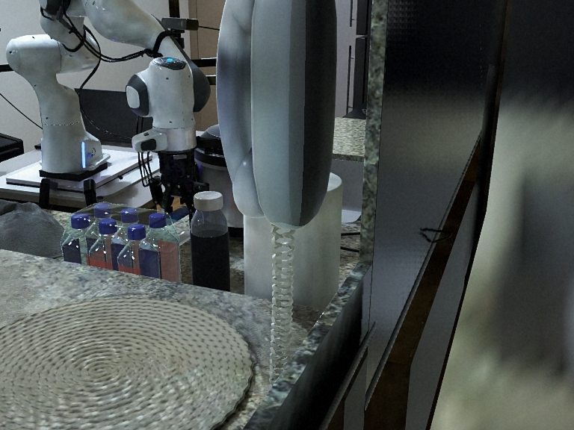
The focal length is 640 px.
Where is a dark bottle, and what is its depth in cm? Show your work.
Location: (216, 238)
Edges: (190, 242), (229, 241)
Apparent size = √((229 − 190)² + (242 − 241)²) = 39 px
Actual size ≈ 6.8 cm
Depth = focal length × actual size ÷ apparent size = 640 × 6.8 ÷ 39 = 111.6 cm
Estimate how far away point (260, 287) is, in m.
1.018
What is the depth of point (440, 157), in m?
1.452
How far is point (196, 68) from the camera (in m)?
1.391
